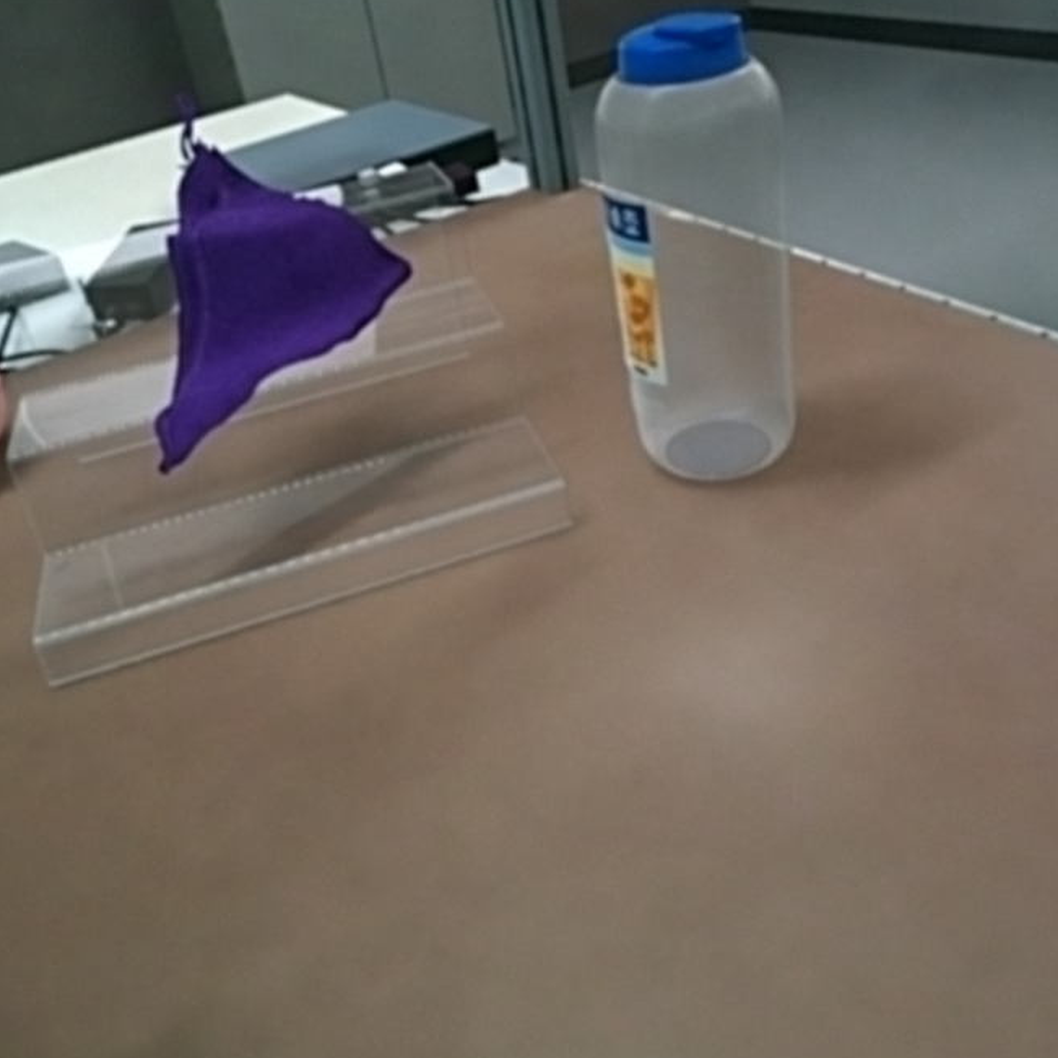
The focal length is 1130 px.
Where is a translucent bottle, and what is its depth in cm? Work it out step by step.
Location: (678, 189)
Endpoints: (614, 279), (788, 260)
Size in pixels = √((788 - 614)² + (279 - 260)²) = 175 px
Actual size ≈ 9.1 cm
Depth = focal length · actual size / size in pixels = 1130 · 9.1 / 175 = 58.8 cm
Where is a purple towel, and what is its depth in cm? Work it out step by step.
Location: (244, 307)
Endpoints: (175, 285), (388, 298)
Size in pixels = √((388 - 175)² + (298 - 285)²) = 213 px
Actual size ≈ 12.5 cm
Depth = focal length · actual size / size in pixels = 1130 · 12.5 / 213 = 66.3 cm
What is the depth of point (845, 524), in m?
0.596
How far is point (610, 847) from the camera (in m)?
0.441
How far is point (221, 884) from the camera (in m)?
0.454
